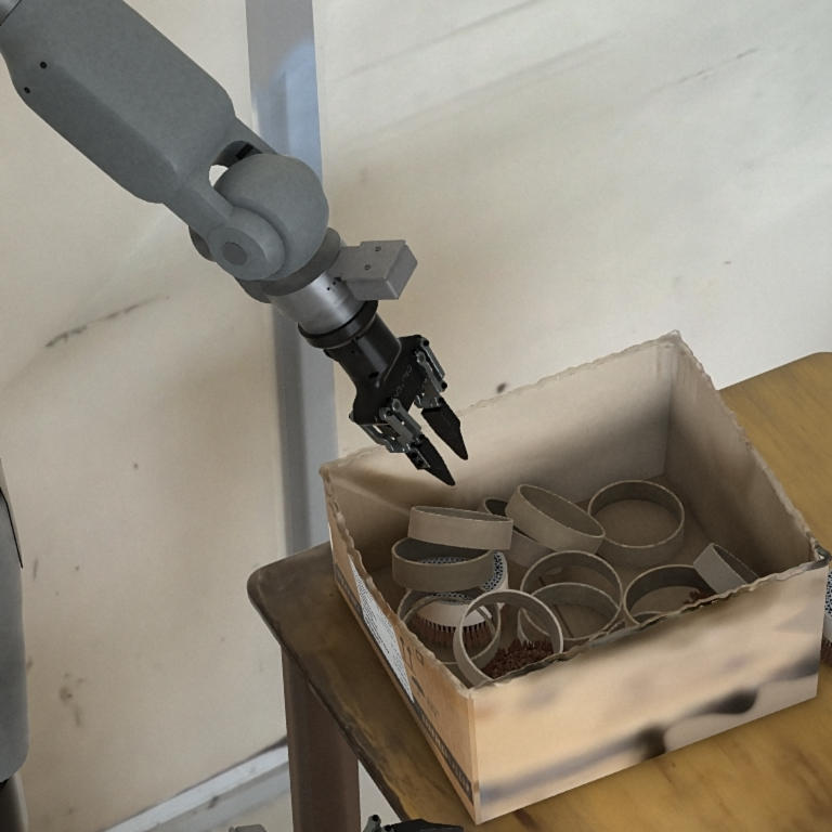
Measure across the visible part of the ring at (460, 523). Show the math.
Physical span: about 8.9 cm
Opposite edges: (409, 521), (511, 534)
Span in the image = sqrt((511 - 409)^2 + (534 - 521)^2) = 103 px
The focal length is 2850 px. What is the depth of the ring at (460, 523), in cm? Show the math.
Depth = focal length * physical span / span in the image = 2850 * 8.9 / 103 = 246.3 cm
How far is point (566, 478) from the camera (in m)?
2.621
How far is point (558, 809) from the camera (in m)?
2.389
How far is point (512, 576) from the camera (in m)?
2.582
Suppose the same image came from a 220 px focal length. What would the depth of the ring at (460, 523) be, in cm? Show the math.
Depth = focal length * physical span / span in the image = 220 * 8.9 / 103 = 19.0 cm
